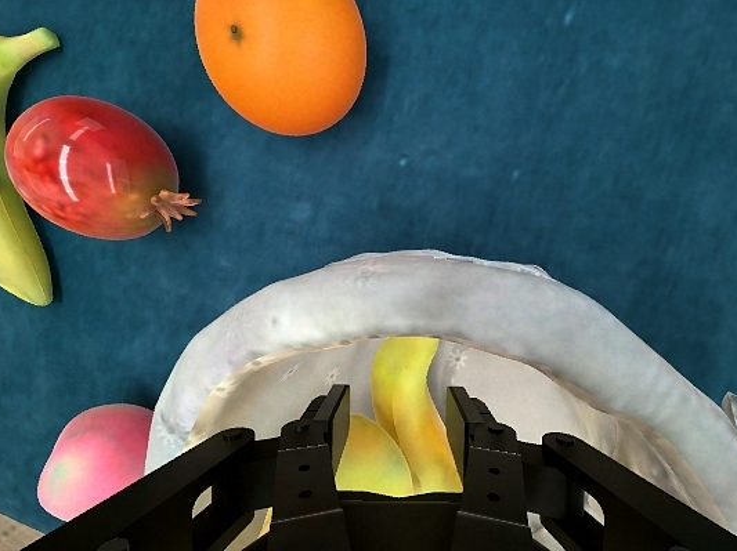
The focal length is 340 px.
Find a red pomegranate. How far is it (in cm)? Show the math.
Pixel: (104, 156)
Edges: (73, 231), (132, 113)
Apparent span = √((132 − 73)² + (231 − 113)²) = 132 px
Real span ≈ 7.3 cm
Distance = focal length × real span ÷ apparent span = 340 × 7.3 ÷ 132 = 18.8 cm
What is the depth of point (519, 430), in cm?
20.2
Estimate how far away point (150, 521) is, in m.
0.069
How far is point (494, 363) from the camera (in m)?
0.199
